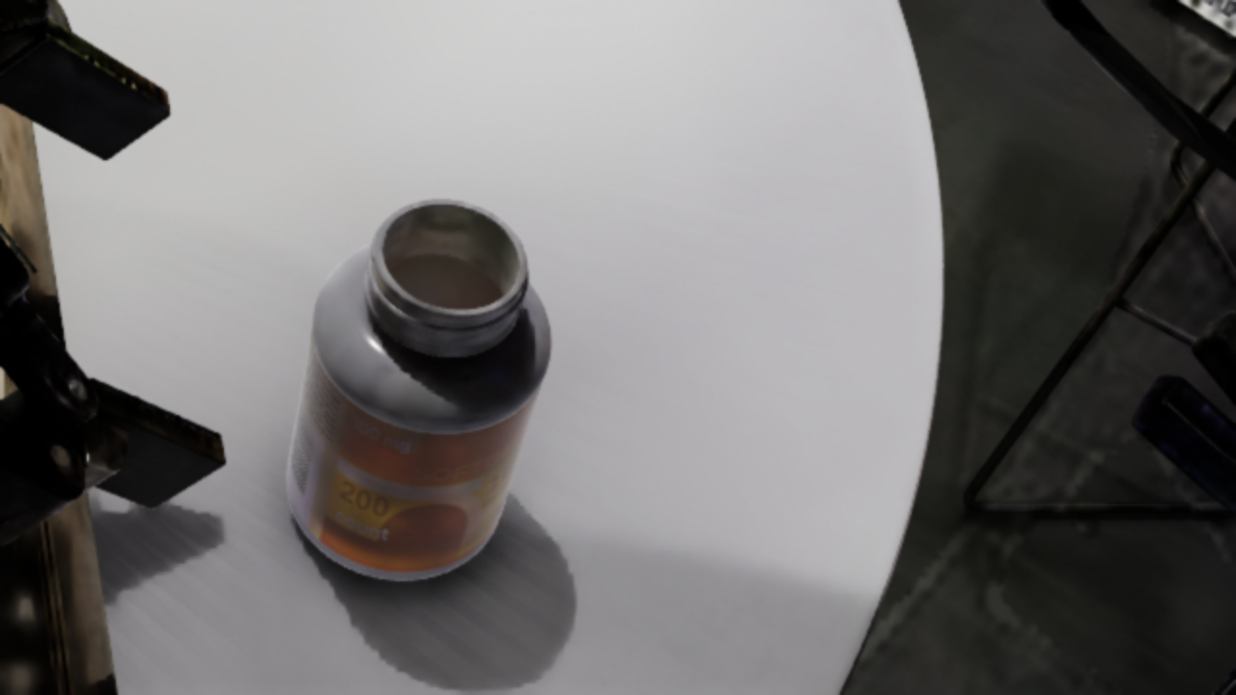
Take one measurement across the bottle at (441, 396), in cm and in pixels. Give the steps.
Physical size ~ 5.4 cm
Opposite edges: (307, 354), (528, 424)
Size in pixels = sqrt((528 - 307)**2 + (424 - 354)**2) = 232 px
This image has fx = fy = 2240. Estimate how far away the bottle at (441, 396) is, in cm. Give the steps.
Distance = focal length * physical size / size in pixels = 2240 * 5.4 / 232 = 52.1 cm
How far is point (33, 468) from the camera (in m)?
0.392
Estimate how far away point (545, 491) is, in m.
0.589
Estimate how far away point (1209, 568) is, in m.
2.001
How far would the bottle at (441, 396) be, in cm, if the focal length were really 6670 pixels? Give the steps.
Distance = focal length * physical size / size in pixels = 6670 * 5.4 / 232 = 155.2 cm
